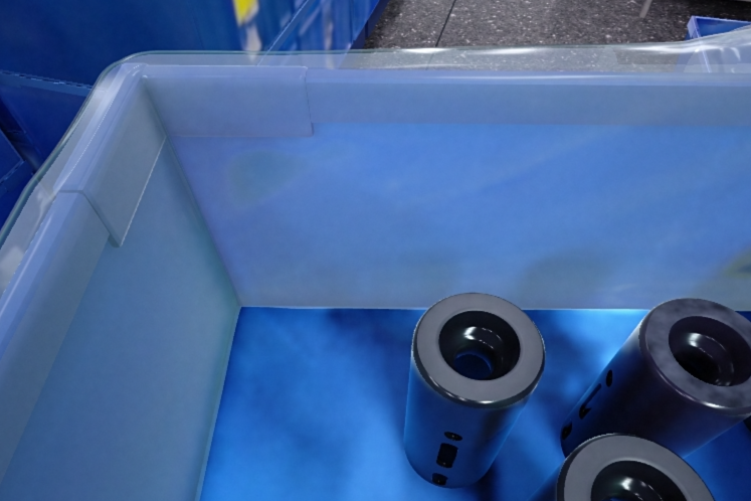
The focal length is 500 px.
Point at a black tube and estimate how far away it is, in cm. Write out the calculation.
Pixel: (716, 371)
Endpoints: (627, 338), (698, 448)
Size in pixels = √((698 - 627)² + (448 - 338)²) = 131 px
True size ≈ 5.4 cm
Depth = focal length × true size / size in pixels = 500 × 5.4 / 131 = 20.6 cm
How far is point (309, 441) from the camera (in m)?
0.287
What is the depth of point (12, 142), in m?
1.188
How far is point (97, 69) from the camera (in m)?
0.936
